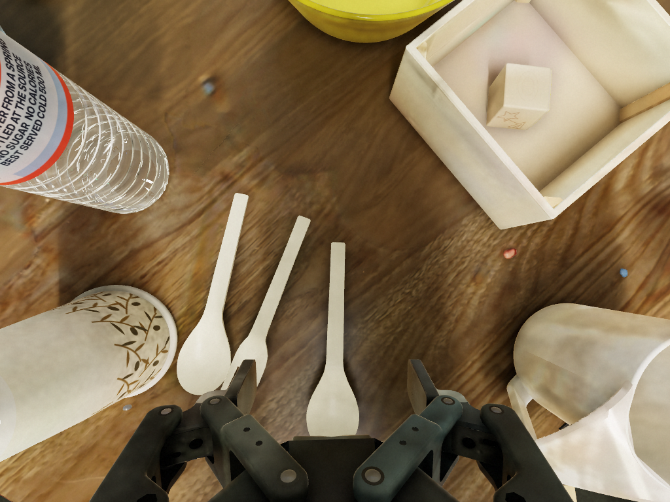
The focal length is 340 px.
[request] The spoon near (211, 351) — depth in meters?
[reply] 0.249 m
[request] Find the depth of the white patterned paper cup near (89, 353). Report lengths in meters.
[reply] 0.182 m
[request] The point at (612, 372) or the wooden block cube near (514, 99), farther from camera?
[reply] the wooden block cube near (514, 99)
[request] If I drew a straight line from the spoon near (211, 351) to the wooden block cube near (514, 99), how long would it be in meters?
[reply] 0.274 m
[request] Say the depth of the fork near (250, 346). Report lengths in meters.
[reply] 0.246 m
[request] What's the additional depth of the point at (591, 202) compared with the point at (645, 20) in meters?
[reply] 0.051 m
